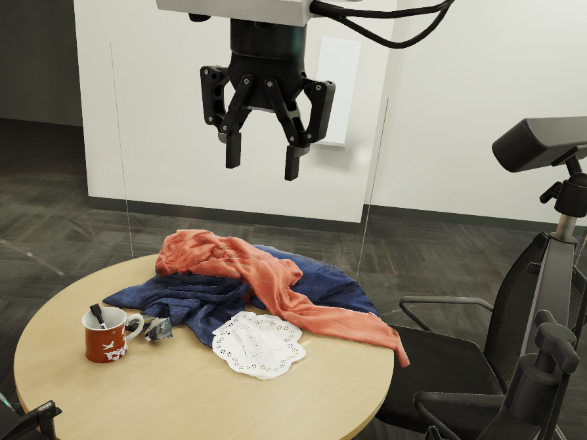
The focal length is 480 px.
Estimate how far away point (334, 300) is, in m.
1.400
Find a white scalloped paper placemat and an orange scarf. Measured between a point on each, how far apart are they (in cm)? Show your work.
White scalloped paper placemat: pixel (234, 344), depth ≈ 117.2 cm
Orange scarf: pixel (319, 320), depth ≈ 128.7 cm
Difference across the image ≈ 20.9 cm
Depth difference = 128.7 − 117.2 = 11.5 cm
Total distance = √(difference across the image² + depth difference²) = √(20.9² + 11.5²) = 23.9 cm
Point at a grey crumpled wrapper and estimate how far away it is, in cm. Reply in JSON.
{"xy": [164, 327], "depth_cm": 115.8}
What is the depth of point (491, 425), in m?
0.243
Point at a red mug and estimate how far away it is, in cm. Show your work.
Position in the image: (111, 341)
Edges: (111, 306), (116, 359)
Apparent span = √((116 − 111)² + (359 − 306)²) = 53 px
Real span ≈ 12.2 cm
Depth = focal length × real span ÷ apparent span = 480 × 12.2 ÷ 53 = 110.5 cm
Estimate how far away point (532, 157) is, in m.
0.363
